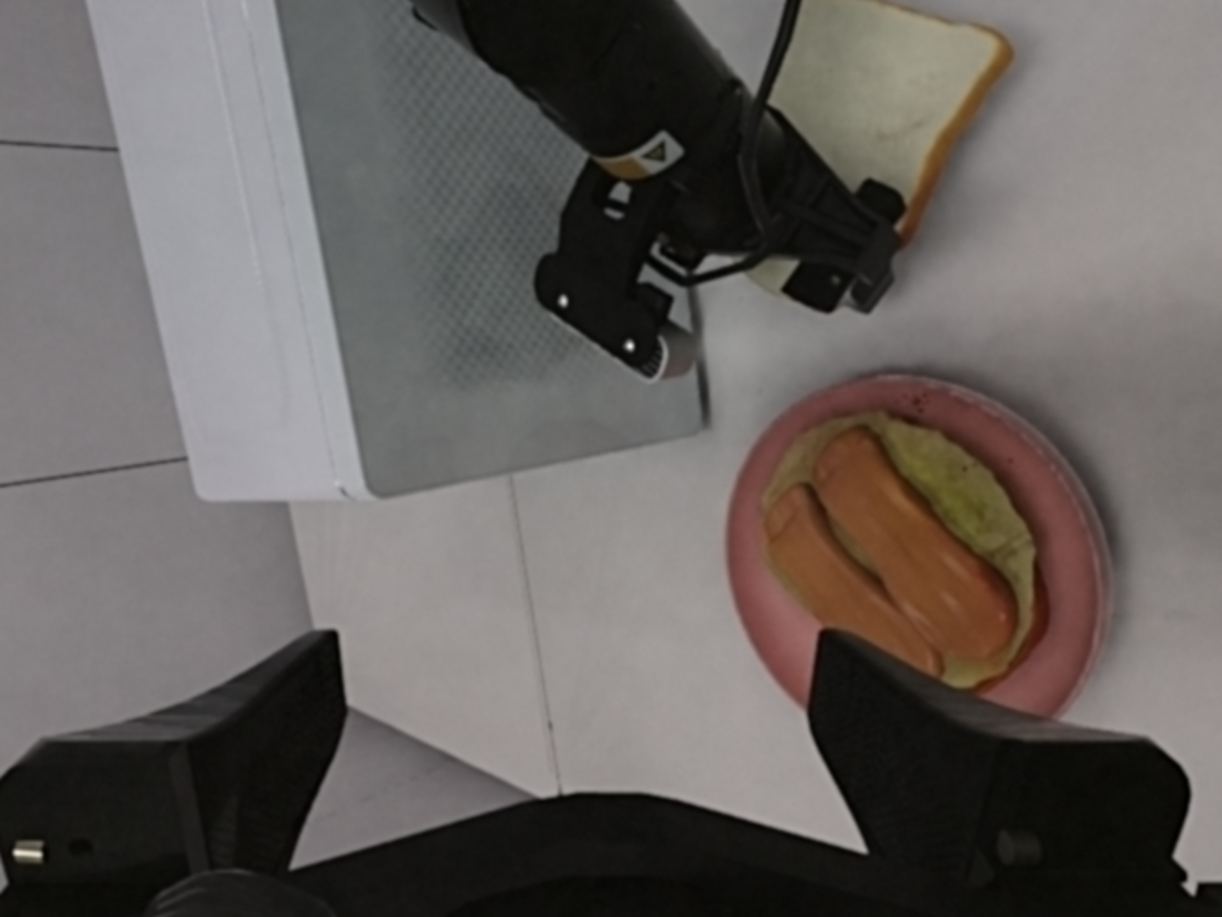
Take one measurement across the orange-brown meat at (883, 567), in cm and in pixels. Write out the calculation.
Physical span: about 12.7 cm
Opposite edges: (807, 482), (968, 661)
Apparent span = sqrt((968 - 807)^2 + (661 - 482)^2) = 241 px
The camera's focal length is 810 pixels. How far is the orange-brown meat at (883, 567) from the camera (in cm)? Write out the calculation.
Distance = focal length * physical span / apparent span = 810 * 12.7 / 241 = 42.7 cm
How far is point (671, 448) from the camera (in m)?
0.576
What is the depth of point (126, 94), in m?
0.541
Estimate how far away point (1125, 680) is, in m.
0.380
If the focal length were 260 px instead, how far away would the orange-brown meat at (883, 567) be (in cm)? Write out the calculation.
Distance = focal length * physical span / apparent span = 260 * 12.7 / 241 = 13.7 cm
